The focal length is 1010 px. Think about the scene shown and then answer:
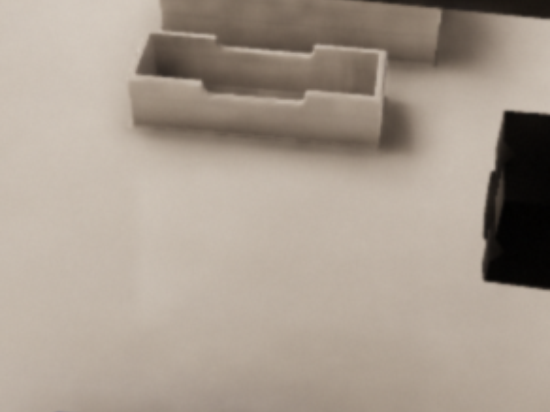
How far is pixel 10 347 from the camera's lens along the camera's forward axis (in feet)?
0.598

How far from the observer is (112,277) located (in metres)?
0.194

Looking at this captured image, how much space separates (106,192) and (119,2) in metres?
0.070

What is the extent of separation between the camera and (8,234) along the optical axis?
0.203 meters

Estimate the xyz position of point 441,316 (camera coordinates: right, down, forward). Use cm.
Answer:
(3.1, 2.1, 18.7)

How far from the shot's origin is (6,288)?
0.192 meters

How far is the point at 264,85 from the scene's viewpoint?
9.26 inches

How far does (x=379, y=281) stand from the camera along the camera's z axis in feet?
0.634

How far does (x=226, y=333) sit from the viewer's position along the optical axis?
18.4 cm

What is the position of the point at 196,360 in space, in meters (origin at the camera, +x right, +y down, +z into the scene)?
(-0.014, 0.028, 0.180)

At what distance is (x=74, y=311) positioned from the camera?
188mm

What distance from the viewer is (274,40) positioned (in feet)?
0.803

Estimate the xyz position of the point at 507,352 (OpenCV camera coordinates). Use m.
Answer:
(0.042, 0.027, 0.180)
